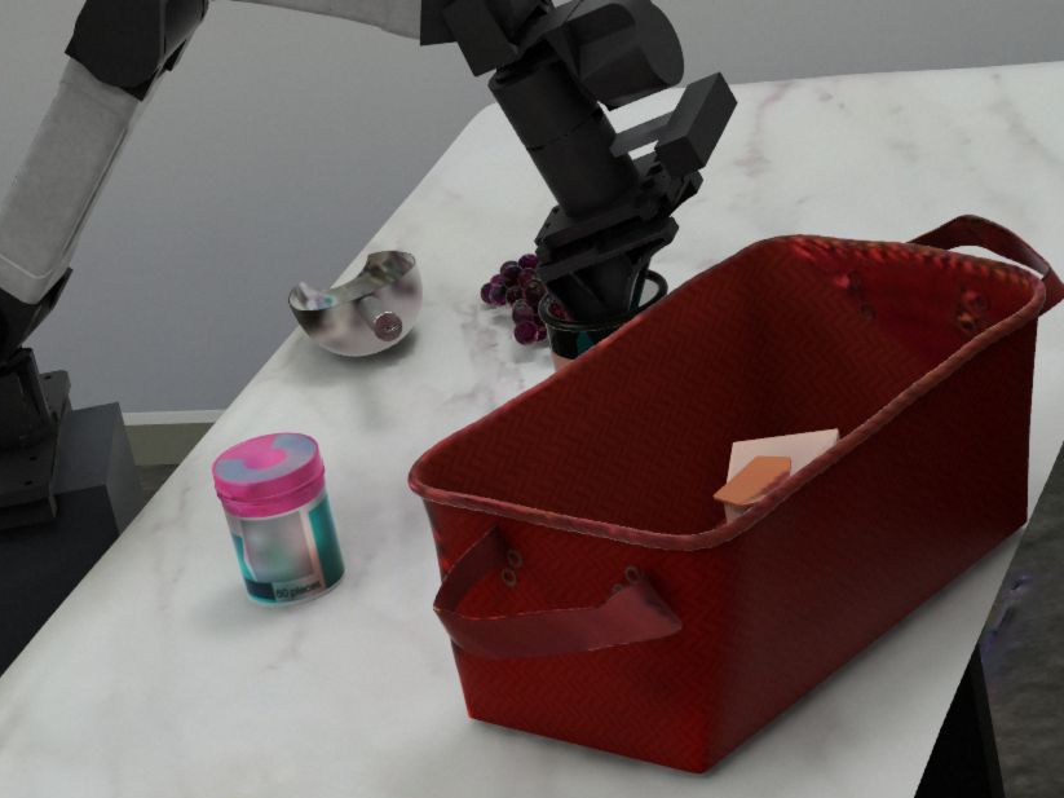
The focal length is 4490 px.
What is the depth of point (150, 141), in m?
4.75
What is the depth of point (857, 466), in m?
2.62
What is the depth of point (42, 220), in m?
3.11
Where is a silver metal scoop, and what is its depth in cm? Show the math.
Pixel: (369, 318)
Endpoints: (305, 331), (422, 283)
Apparent size = √((422 - 305)² + (331 - 283)²) = 126 px
True size ≈ 9.2 cm
Distance from the camera = focal length × true size / apparent size = 4490 × 9.2 / 126 = 327.8 cm
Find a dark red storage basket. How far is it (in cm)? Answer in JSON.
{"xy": [569, 587], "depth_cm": 261.8}
